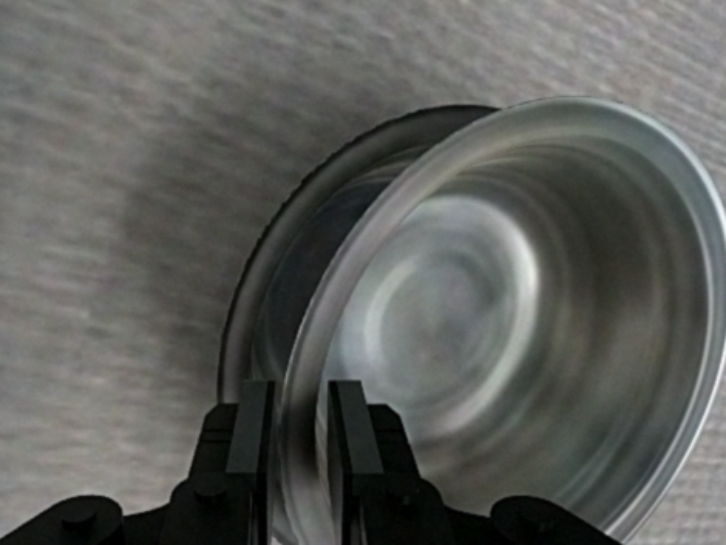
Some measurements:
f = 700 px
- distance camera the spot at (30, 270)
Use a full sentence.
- Looking through the camera, the spot at (30, 270) is about 176 millimetres away.
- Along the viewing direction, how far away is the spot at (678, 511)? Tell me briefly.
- The depth of the spot at (678, 511) is 347 millimetres.
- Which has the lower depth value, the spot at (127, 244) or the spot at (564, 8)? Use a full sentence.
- In the depth comparison of the spot at (127, 244) and the spot at (564, 8), the closer one is the spot at (127, 244).
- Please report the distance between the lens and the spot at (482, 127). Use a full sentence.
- The spot at (482, 127) has a depth from the camera of 142 millimetres.
